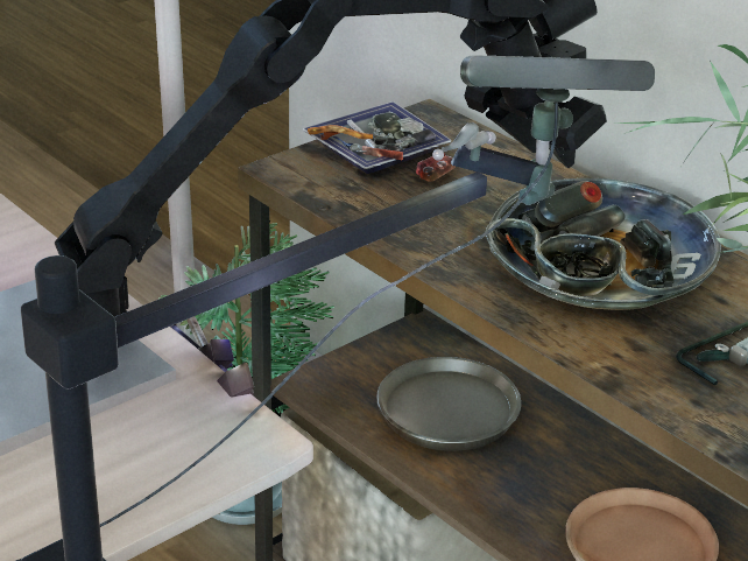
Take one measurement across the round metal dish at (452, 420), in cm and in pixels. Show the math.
Real span ≈ 20.2 cm
Edge pixels: (377, 404), (520, 404)
Apparent span = 520 - 377 = 143 px
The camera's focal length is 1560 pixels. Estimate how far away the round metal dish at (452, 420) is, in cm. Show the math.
Depth = focal length * real span / apparent span = 1560 * 20.2 / 143 = 220.4 cm
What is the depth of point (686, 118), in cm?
149.7
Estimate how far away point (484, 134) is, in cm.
143.5
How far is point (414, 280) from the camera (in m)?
1.869
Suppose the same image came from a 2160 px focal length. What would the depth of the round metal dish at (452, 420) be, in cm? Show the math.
Depth = focal length * real span / apparent span = 2160 * 20.2 / 143 = 305.1 cm
